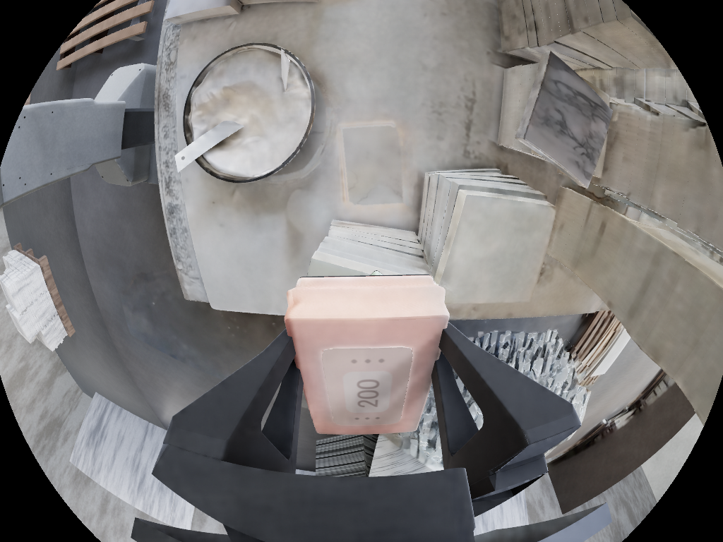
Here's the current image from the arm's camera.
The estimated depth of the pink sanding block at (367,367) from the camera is 10.3 cm.
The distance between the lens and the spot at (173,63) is 20.1 cm.
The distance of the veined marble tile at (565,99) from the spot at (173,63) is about 45.7 cm.
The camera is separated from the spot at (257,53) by 17.9 cm.
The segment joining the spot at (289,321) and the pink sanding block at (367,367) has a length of 3.8 cm.
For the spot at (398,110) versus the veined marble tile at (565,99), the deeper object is the spot at (398,110).
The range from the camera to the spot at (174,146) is 26.0 cm.
